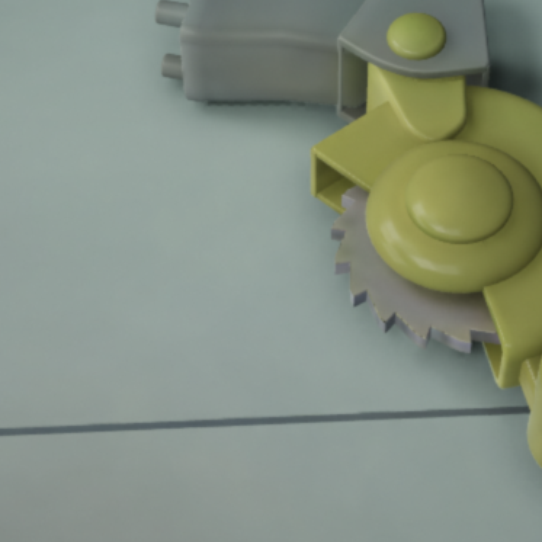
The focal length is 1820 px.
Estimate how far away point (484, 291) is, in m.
0.483
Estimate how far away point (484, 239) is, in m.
0.483
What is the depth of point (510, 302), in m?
0.480
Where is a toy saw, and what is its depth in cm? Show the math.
Position in the image: (462, 263)
Opposite edges: (334, 260), (528, 100)
Span in the image = sqrt((528 - 334)**2 + (260 - 100)**2) = 251 px
True span ~ 7.3 cm
Distance = focal length * true span / span in the image = 1820 * 7.3 / 251 = 52.9 cm
